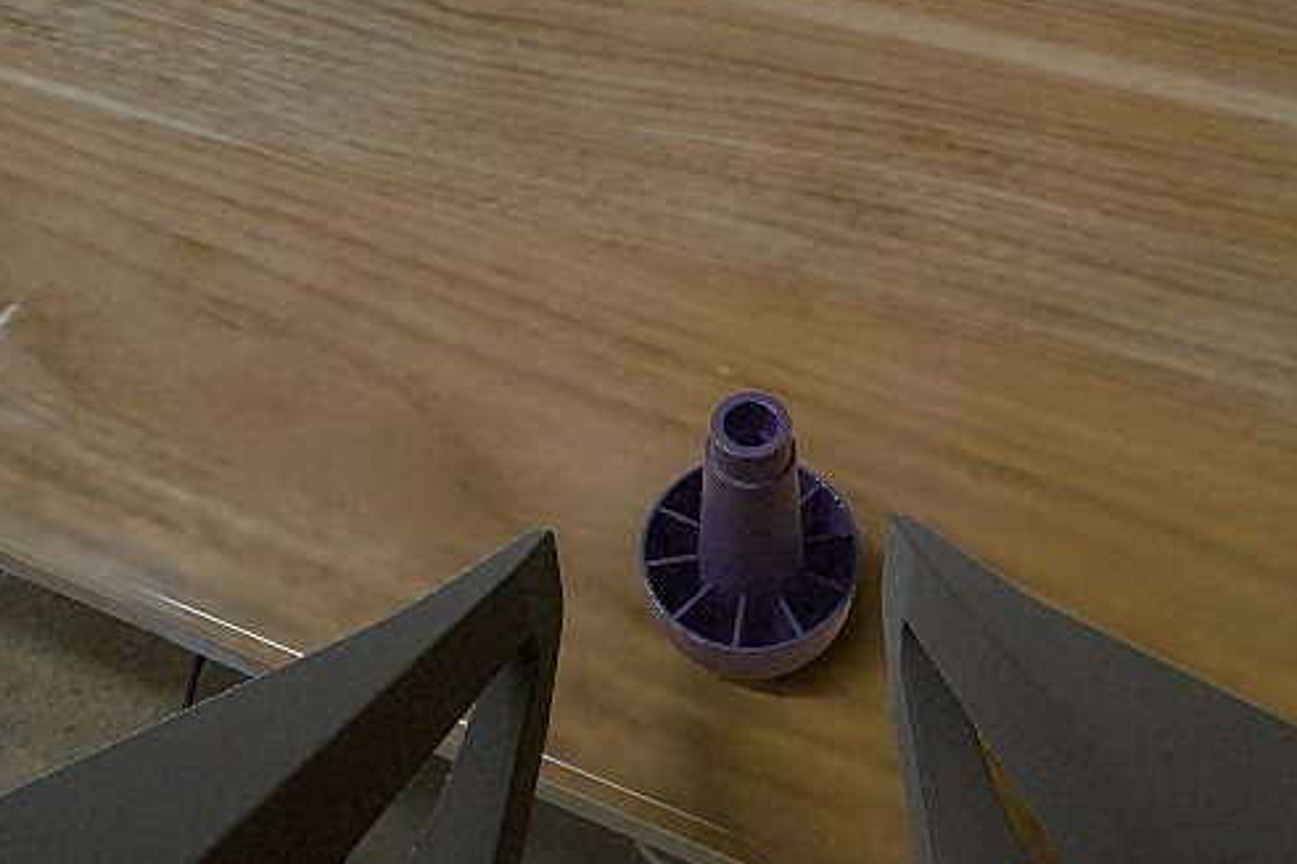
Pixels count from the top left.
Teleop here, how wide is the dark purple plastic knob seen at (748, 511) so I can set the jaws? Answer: about 3.7 centimetres
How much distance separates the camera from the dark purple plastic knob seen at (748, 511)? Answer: about 11.8 centimetres
